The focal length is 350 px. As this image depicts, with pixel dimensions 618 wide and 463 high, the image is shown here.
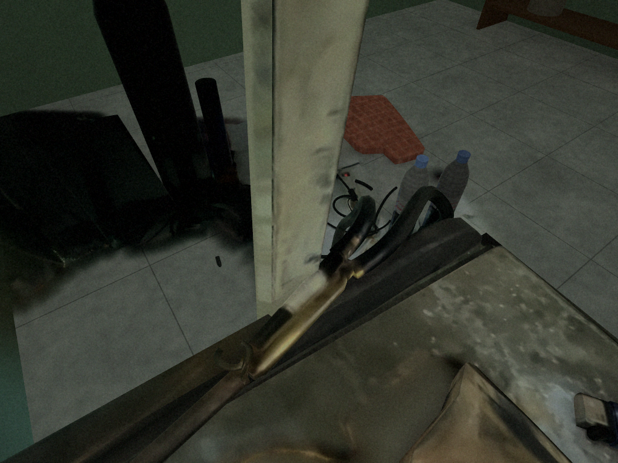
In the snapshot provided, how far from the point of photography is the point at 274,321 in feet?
0.608

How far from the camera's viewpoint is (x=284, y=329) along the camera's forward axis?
0.611ft

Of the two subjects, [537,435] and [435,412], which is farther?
[435,412]

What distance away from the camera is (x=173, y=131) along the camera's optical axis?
1.085 metres

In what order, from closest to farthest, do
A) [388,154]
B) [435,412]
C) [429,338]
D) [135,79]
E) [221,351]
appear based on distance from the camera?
1. [221,351]
2. [435,412]
3. [429,338]
4. [135,79]
5. [388,154]

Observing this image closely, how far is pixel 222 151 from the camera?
4.012 feet

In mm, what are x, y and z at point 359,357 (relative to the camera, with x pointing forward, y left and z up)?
(233, -33, -83)

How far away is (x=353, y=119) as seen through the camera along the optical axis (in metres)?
1.638

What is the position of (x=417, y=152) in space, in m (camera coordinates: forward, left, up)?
(1.483, -0.457, 0.335)

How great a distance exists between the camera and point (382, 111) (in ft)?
5.517

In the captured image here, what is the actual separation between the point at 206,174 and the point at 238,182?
0.418 feet

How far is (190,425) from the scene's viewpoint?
160 millimetres

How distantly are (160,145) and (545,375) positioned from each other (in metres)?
1.145

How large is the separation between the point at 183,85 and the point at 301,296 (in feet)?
3.378

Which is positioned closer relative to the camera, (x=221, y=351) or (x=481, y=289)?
(x=221, y=351)

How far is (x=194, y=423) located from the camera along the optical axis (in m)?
0.161

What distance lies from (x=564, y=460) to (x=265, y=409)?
6.36 inches
